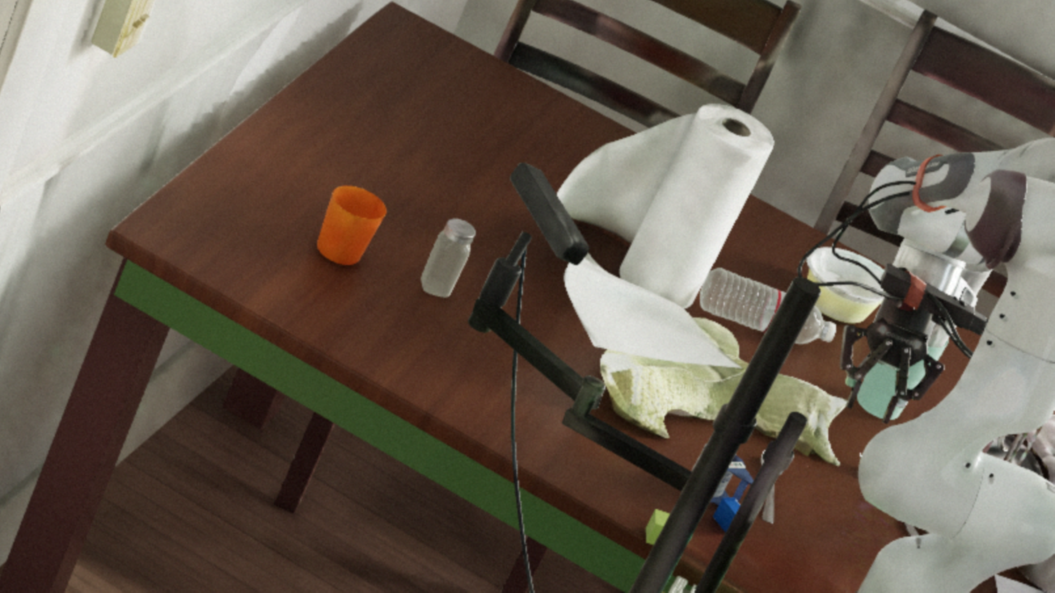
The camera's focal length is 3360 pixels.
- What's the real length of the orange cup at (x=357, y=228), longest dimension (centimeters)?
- 11 cm
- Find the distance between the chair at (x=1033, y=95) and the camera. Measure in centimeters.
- 541 cm
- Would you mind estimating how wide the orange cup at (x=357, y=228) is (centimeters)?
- 7 cm
